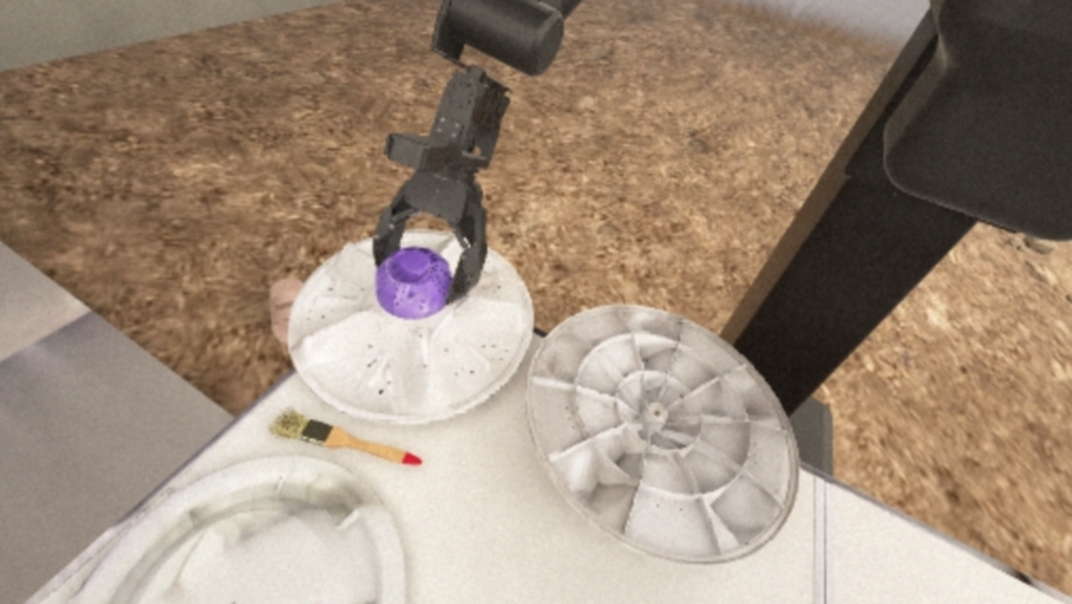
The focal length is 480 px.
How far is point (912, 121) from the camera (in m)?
0.45
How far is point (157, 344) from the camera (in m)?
1.34
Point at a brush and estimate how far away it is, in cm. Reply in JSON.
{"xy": [304, 427], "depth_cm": 51.8}
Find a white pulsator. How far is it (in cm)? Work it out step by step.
Pixel: (340, 342)
Edge pixels: (288, 327), (533, 327)
Apparent span = 533 − 288 = 245 px
True span ≈ 31.1 cm
Distance from the camera = focal length × true span ÷ apparent span = 480 × 31.1 ÷ 245 = 60.9 cm
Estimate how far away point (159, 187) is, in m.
1.83
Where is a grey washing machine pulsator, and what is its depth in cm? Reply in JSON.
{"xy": [672, 407], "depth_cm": 57.1}
